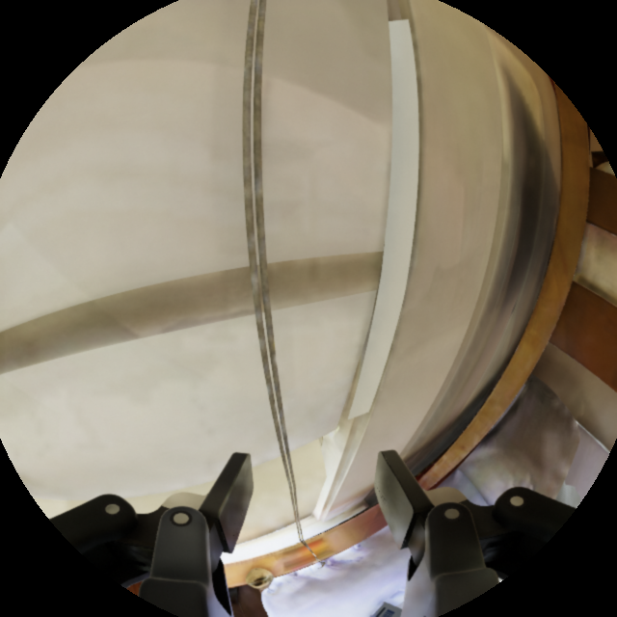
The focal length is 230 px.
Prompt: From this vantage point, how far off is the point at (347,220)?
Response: 10 centimetres

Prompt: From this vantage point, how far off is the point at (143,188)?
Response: 6 centimetres

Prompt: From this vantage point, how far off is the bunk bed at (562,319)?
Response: 17 centimetres

